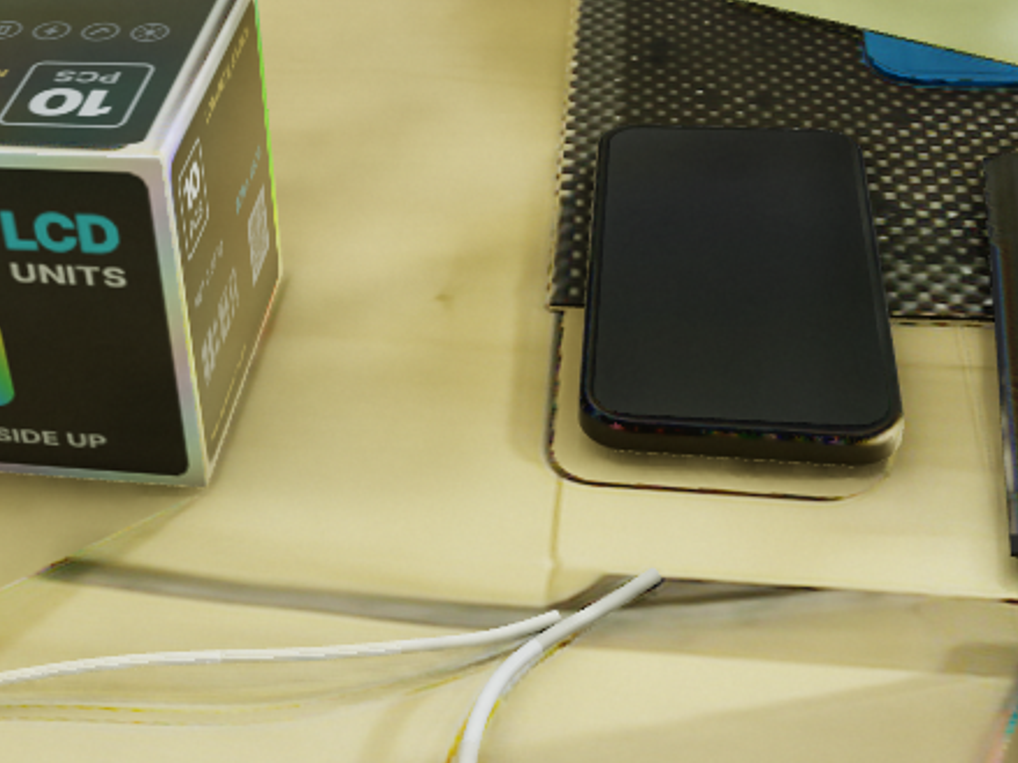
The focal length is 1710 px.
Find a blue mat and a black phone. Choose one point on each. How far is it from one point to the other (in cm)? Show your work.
Blue mat: pixel (928, 63), depth ≈ 55.1 cm
Black phone: pixel (771, 249), depth ≈ 46.4 cm
Difference across the image ≈ 10.3 cm
Depth difference = 55.1 − 46.4 = 8.7 cm
Straight-line distance = √(difference across the image² + depth difference²) = √(10.3² + 8.7²) = 13.5 cm
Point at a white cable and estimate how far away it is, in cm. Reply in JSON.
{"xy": [534, 625], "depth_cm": 37.5}
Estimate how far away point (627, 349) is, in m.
0.43
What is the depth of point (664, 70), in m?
0.57
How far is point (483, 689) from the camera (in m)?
0.36
